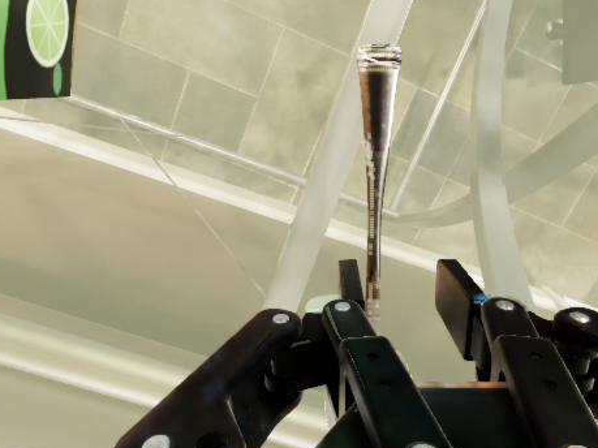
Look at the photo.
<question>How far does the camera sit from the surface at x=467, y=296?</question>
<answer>13.1cm</answer>
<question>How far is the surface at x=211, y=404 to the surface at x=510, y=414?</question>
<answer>6.1cm</answer>
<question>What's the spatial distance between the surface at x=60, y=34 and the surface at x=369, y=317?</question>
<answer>16.6cm</answer>
